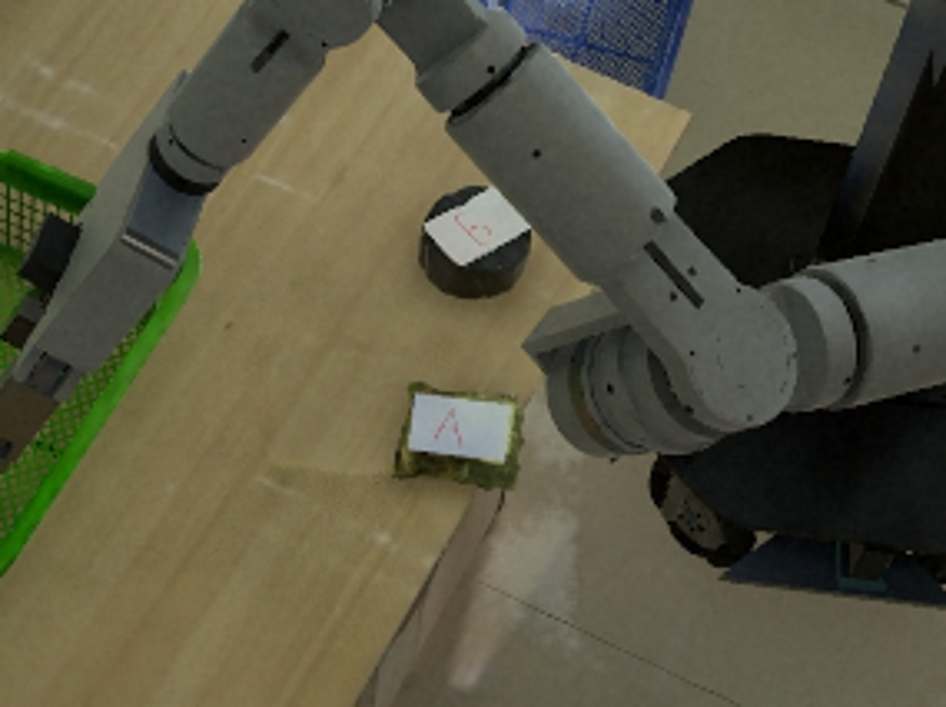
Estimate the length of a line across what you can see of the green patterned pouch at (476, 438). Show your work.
Real span ≈ 9.4 cm
Endpoints: (402, 430), (524, 444)
Span in pixels = sqrt((524 - 402)^2 + (444 - 430)^2) = 123 px
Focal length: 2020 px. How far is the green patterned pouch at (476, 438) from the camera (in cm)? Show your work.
Distance from the camera = focal length * real span / span in pixels = 2020 * 9.4 / 123 = 154.4 cm
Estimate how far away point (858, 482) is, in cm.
210.8
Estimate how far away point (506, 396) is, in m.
1.563
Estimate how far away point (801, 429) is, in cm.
213.6
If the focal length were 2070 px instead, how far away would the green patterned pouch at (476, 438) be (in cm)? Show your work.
Distance from the camera = focal length * real span / span in pixels = 2070 * 9.4 / 123 = 158.2 cm
